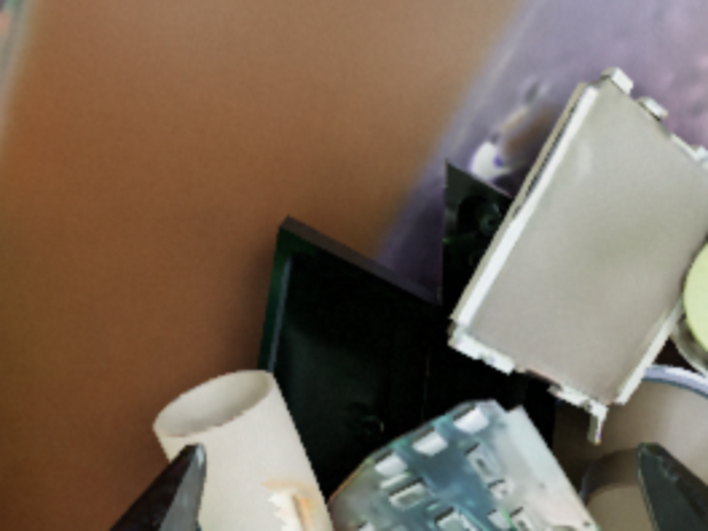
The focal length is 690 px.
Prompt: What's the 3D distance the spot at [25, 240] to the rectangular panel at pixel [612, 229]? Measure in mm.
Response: 170 mm

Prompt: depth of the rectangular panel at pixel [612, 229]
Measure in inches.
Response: 7.0 in

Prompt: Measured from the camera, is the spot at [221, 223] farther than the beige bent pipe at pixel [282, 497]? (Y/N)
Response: Y

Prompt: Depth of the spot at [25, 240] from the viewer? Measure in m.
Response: 0.215 m

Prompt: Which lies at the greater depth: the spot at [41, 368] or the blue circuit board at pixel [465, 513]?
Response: the spot at [41, 368]

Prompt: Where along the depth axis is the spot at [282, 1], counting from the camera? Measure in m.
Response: 0.192 m

